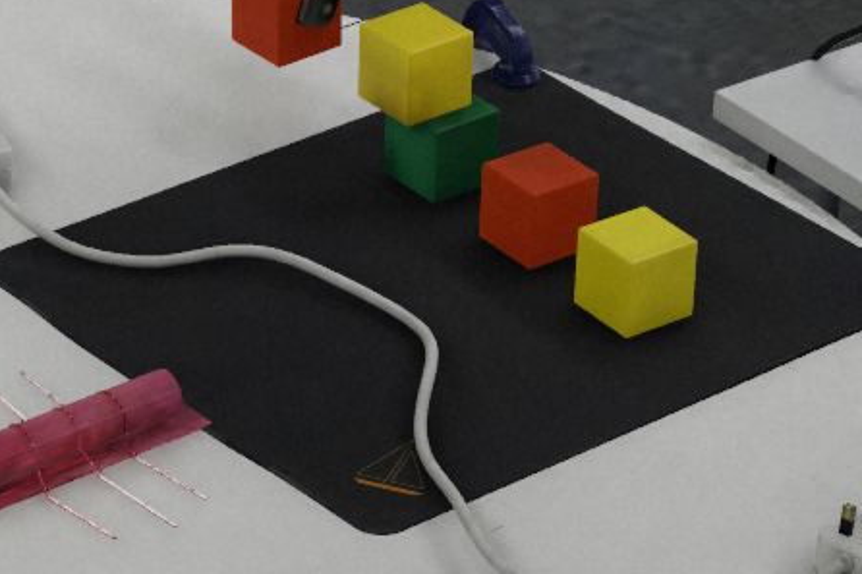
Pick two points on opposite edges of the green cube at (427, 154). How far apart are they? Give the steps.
Physical size ~ 7.2 cm
Edge pixels: (384, 165), (498, 137)
Size in the image = sqrt((498 - 384)**2 + (165 - 137)**2) = 117 px
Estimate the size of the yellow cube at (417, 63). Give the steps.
Physical size ~ 6.7 cm
Edge pixels: (359, 63), (471, 63)
Size in the image = 471 - 359 = 112 px
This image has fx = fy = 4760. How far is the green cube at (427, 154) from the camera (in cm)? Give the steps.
Distance = focal length * physical size / size in the image = 4760 * 7.2 / 117 = 292.9 cm
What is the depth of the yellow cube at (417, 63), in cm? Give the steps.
Distance = focal length * physical size / size in the image = 4760 * 6.7 / 112 = 284.8 cm
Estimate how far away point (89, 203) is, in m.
2.855
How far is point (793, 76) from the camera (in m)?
2.956
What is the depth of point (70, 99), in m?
2.973
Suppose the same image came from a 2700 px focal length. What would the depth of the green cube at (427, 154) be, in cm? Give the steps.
Distance = focal length * physical size / size in the image = 2700 * 7.2 / 117 = 166.2 cm
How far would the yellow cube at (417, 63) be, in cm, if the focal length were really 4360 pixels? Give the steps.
Distance = focal length * physical size / size in the image = 4360 * 6.7 / 112 = 260.8 cm
